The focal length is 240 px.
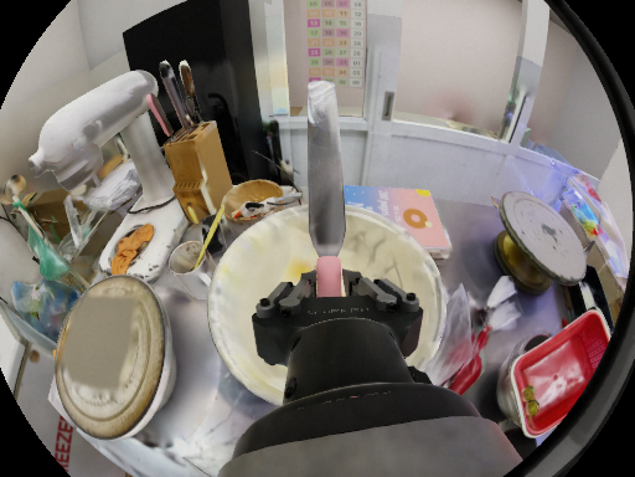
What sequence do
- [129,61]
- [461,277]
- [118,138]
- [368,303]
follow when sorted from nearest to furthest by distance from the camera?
[368,303]
[461,277]
[129,61]
[118,138]

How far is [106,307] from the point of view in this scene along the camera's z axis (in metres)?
0.279

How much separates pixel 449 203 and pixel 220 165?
0.645 m

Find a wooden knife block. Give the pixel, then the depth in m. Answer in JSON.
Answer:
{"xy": [191, 174], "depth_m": 0.481}

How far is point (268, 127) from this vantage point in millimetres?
1025

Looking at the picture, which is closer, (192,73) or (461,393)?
(461,393)

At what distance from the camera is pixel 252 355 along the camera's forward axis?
20.5 centimetres

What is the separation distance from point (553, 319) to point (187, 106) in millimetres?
1020

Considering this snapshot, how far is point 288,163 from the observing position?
1.140 metres

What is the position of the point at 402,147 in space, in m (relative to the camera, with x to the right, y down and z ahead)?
(0.407, -0.437, 1.025)

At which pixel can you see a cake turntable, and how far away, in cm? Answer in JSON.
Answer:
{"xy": [541, 255], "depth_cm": 32.3}

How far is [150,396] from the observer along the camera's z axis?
200 mm

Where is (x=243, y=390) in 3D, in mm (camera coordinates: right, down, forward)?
(-118, 244, 312)

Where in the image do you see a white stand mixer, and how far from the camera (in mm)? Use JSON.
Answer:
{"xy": [79, 129], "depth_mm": 231}

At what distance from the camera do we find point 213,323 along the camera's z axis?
0.182 meters

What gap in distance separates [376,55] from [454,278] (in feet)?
2.839

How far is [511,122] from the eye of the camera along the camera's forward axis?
78.9 centimetres

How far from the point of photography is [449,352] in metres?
0.285

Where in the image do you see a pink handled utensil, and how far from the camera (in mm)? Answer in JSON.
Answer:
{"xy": [329, 273], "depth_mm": 223}

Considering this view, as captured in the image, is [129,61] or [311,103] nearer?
[311,103]

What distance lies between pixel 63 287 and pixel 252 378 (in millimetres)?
1231
